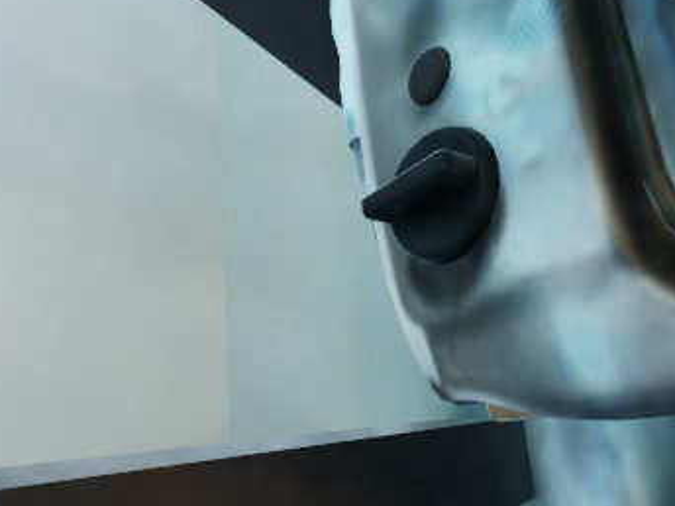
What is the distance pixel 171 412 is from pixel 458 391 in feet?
3.827

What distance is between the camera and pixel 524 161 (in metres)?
0.157

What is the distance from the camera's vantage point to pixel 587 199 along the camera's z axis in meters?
0.142

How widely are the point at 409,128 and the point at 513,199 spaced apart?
0.059 m

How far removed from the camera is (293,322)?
128.9 centimetres

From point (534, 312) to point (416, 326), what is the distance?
0.177ft

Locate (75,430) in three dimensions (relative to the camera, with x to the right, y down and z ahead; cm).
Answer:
(-57.0, 38.8, 96.0)

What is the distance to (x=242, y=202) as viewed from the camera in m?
1.493

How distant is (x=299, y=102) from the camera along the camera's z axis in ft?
4.750

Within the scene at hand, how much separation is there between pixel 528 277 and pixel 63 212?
1.158 metres

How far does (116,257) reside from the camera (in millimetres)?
1163

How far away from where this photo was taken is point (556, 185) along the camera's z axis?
14.9 centimetres

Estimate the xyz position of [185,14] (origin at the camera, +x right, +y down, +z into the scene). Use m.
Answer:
(-0.508, -0.745, 1.620)

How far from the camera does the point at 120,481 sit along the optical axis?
26.1 centimetres
